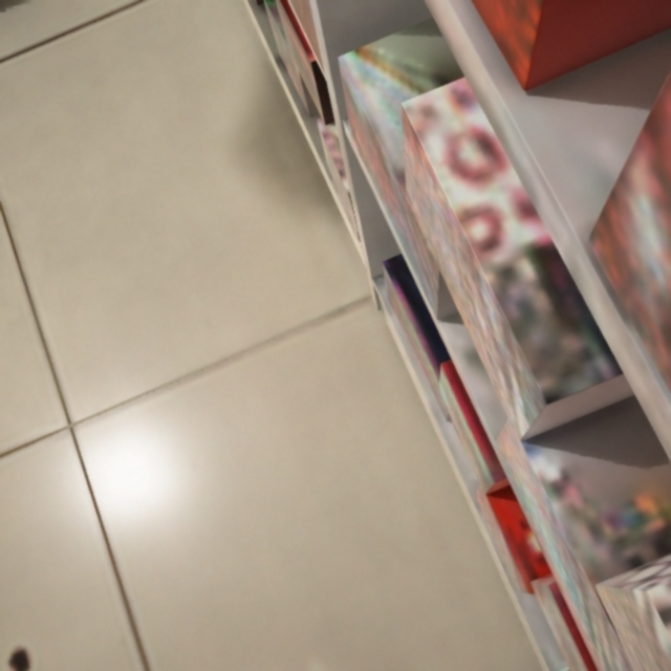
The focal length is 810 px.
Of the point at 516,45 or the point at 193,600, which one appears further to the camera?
the point at 193,600

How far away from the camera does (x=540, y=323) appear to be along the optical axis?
0.250 meters

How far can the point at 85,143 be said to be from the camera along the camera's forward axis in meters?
0.871

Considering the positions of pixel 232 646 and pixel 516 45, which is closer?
pixel 516 45

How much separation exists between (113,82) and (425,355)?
1.695 ft

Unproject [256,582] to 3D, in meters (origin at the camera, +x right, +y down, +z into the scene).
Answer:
(-0.071, 0.222, 0.727)

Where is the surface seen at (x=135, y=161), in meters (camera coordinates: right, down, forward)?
(-0.212, -0.184, 0.858)

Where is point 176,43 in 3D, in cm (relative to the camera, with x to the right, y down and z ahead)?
(-17.5, -32.2, 89.3)

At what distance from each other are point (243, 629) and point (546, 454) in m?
0.486

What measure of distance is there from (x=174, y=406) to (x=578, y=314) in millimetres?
583

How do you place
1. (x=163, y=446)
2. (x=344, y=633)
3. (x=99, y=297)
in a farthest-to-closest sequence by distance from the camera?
(x=99, y=297) > (x=163, y=446) > (x=344, y=633)

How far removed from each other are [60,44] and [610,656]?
2.799 feet

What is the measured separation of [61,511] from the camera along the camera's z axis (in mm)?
764

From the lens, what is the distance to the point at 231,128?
85.7 centimetres

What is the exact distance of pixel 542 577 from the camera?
0.524 m

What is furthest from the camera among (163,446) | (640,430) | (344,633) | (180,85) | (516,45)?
(180,85)

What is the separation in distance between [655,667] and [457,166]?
0.171 metres

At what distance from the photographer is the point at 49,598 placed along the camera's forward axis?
0.743m

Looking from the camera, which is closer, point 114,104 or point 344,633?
point 344,633

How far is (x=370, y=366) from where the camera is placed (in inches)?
30.31

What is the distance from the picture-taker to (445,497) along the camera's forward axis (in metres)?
0.729

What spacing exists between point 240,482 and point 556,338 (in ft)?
1.789

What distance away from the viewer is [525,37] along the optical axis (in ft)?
0.516
